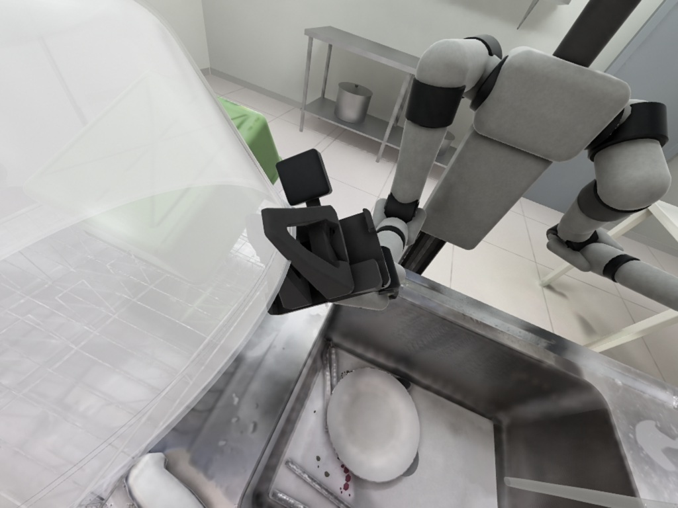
what depth is the white plate located at (373, 445) at About 23.0 inches.
what depth is the surface at (496, 443) at About 25.5 inches.
what depth is the surface at (496, 364) at About 22.3 inches.
